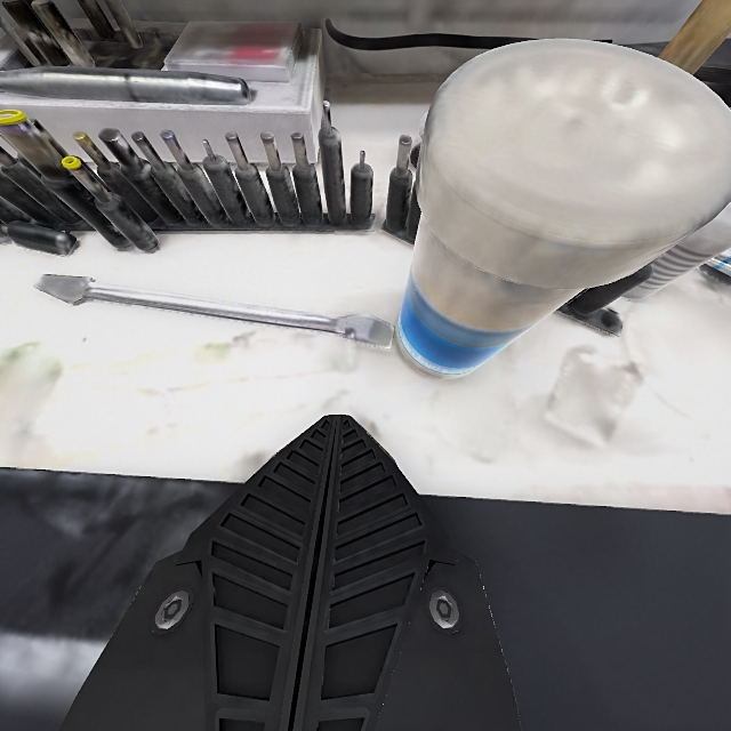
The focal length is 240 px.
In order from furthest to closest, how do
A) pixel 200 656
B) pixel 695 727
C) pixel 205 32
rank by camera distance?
1. pixel 205 32
2. pixel 695 727
3. pixel 200 656

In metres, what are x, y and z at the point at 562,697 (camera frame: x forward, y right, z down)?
(0.069, 0.057, 0.096)

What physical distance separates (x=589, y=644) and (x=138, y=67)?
1.181 ft

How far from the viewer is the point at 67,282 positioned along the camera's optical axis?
4.69 inches

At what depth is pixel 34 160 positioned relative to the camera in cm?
9.3

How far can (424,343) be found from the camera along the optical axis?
0.280ft

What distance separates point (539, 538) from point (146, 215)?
0.232 meters

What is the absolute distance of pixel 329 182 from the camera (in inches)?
4.38

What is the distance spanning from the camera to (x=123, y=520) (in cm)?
8.4

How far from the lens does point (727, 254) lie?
12.0 centimetres

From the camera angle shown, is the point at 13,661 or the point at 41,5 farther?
the point at 41,5

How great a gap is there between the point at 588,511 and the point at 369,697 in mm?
96

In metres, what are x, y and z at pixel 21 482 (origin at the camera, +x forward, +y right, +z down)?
(0.088, -0.126, 0.043)

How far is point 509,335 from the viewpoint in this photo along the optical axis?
67 millimetres

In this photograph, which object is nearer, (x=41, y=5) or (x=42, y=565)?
(x=42, y=565)

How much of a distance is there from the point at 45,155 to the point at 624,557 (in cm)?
25.7

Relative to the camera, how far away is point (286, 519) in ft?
0.171
